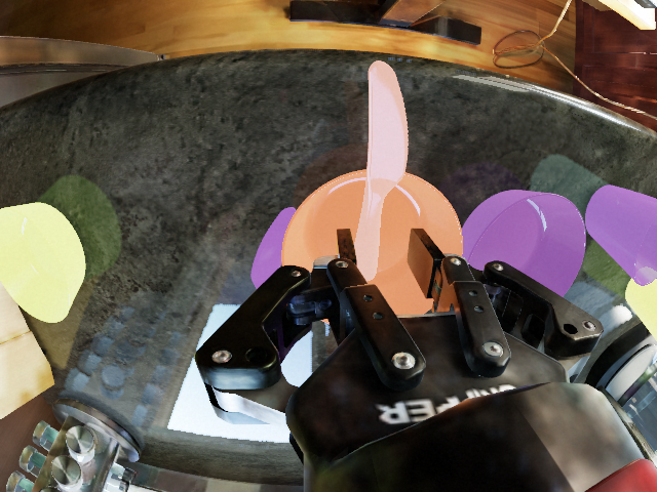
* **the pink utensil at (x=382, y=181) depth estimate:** 17.7 centimeters.
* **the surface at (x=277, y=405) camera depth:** 7.5 centimeters.
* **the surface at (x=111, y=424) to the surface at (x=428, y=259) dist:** 52.3 centimeters.
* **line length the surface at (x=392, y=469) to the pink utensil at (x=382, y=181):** 15.7 centimeters.
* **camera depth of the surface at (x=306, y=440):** 6.2 centimeters.
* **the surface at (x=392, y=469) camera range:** 3.8 centimeters.
